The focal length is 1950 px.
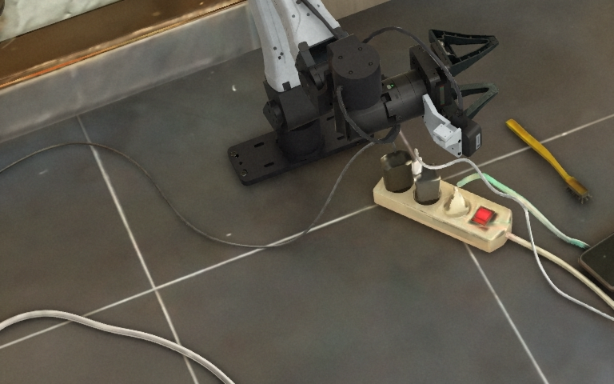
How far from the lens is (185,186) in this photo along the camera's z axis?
2.712m

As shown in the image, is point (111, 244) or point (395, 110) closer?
point (395, 110)

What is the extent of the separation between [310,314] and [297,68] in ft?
1.110

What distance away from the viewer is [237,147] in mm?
2732

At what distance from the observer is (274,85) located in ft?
8.519

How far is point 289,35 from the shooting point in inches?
95.02

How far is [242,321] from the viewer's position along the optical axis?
8.390ft

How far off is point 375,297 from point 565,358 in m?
0.264

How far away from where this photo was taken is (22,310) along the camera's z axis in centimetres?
260.3

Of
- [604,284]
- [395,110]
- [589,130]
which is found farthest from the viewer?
[589,130]

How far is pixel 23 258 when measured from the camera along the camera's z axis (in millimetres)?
2659

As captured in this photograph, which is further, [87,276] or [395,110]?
[87,276]

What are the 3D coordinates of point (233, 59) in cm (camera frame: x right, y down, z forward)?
(-10.7, -19.3, 285.4)

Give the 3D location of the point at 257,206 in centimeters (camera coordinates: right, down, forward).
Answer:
(-6.8, 1.9, 267.7)

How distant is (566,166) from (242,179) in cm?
44.4

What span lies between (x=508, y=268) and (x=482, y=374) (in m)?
0.169

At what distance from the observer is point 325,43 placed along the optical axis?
2401 millimetres

